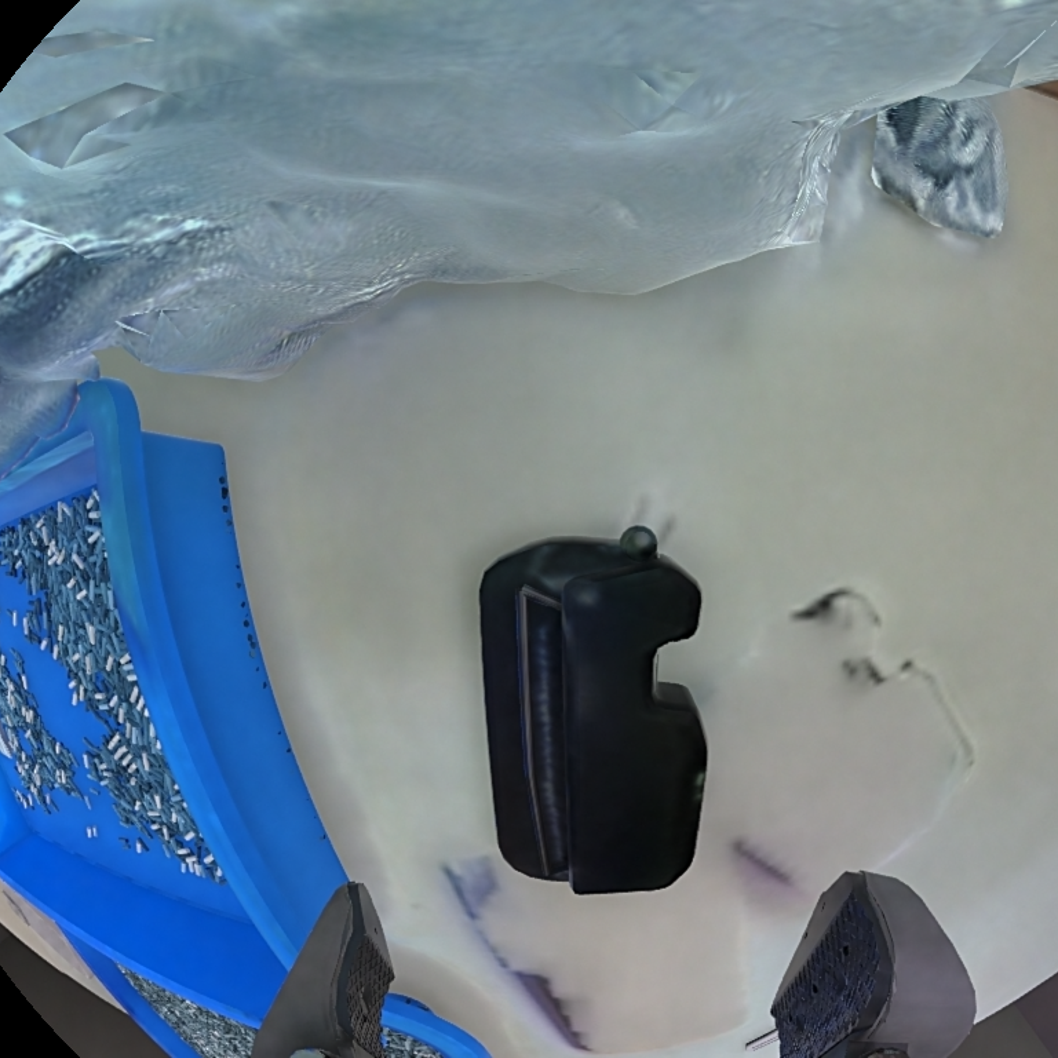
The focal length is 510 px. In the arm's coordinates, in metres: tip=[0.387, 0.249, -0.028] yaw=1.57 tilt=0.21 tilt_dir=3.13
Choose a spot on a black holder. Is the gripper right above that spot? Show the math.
Black holder: pixel (637, 741)
Where the gripper would land: (595, 802)
Offset right in the image ≈ 0.011 m
Offset up in the image ≈ 0.020 m
Image right, in the arm's axes = (cos(yaw), sin(yaw)) = (cos(1.57), sin(1.57)) = (0.001, 1.000)
Image up, in the arm's axes = (-sin(yaw), cos(yaw)) = (-1.000, 0.001)
Move = offset right × image right + offset up × image up = 0.011 × (0.001, 1.000) + 0.020 × (-1.000, 0.001) = (-0.020, 0.011) m
Target = tip + move = (0.387, 0.249) + (-0.020, 0.011) = (0.367, 0.260) m
Length of the move = √((-0.020)² + 0.011²) = 0.023 m
Lined up (within 0.02 m)? 0.023 ≥ 0.02, so no
